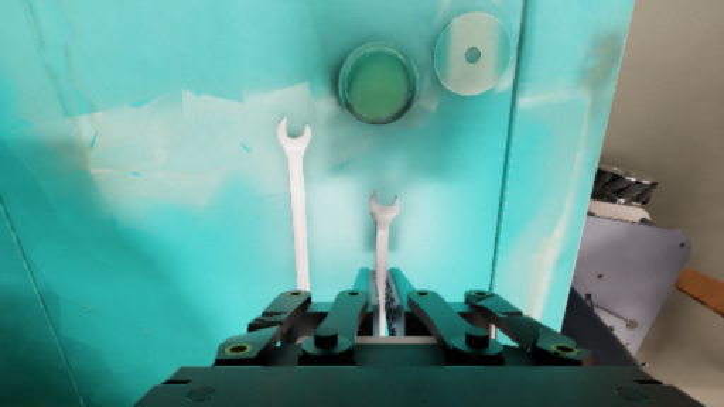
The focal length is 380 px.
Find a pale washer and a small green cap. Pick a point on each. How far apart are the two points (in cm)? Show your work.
Pale washer: at (481, 77), depth: about 19.1 cm
Small green cap: at (375, 72), depth: about 17.7 cm
Difference in the image plane: about 5.3 cm
Depth difference = 19.1 - 17.7 = 1.4 cm
Straight-line distance = sqrt(difference in the image plane^2 + depth difference^2) = sqrt(5.3^2 + 1.4^2) = 5.5 cm
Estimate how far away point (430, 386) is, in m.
0.067
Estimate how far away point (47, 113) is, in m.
0.201
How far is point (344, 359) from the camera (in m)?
0.084
